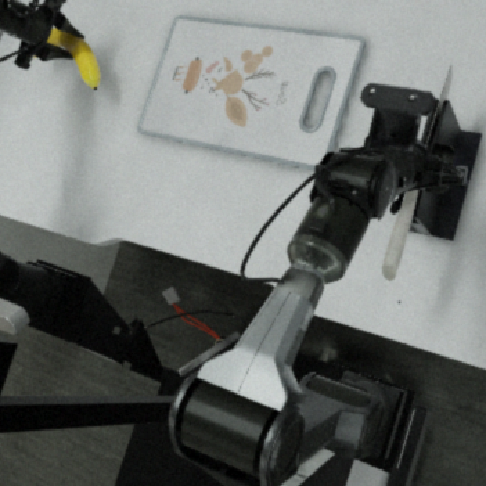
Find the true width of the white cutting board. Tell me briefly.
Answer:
In reality, the white cutting board is 22.6 cm wide.
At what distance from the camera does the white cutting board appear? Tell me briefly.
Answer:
Along the camera's viewing axis, the white cutting board is 112.9 cm out.
